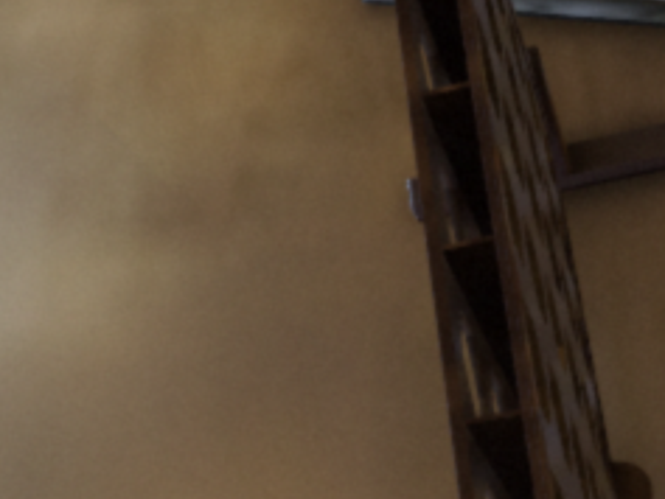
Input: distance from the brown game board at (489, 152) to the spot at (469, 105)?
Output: About 19 mm
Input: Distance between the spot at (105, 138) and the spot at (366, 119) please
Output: About 119 mm
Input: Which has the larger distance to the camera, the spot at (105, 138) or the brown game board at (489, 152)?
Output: The spot at (105, 138)
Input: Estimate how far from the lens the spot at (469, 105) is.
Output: About 280 mm
